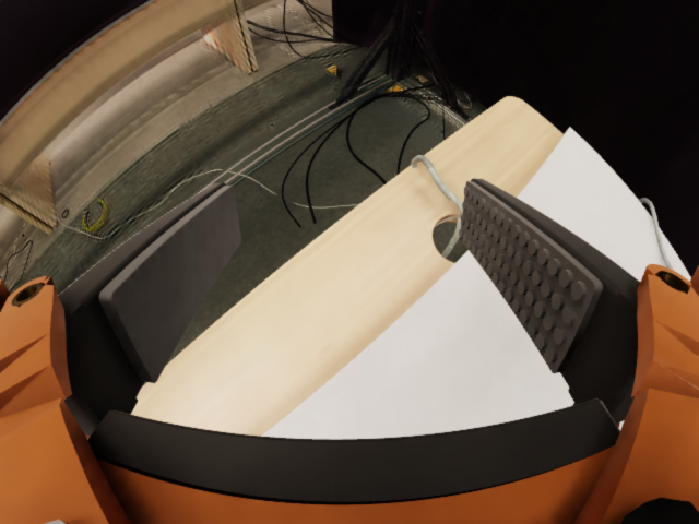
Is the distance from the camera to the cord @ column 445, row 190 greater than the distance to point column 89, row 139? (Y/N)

N

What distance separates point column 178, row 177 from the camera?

Looks like 102.8 centimetres.

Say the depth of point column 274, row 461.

1.8 centimetres, roughly.

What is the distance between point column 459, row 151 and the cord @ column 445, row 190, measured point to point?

approx 8.8 centimetres

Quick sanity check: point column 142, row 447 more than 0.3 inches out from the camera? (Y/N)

Y

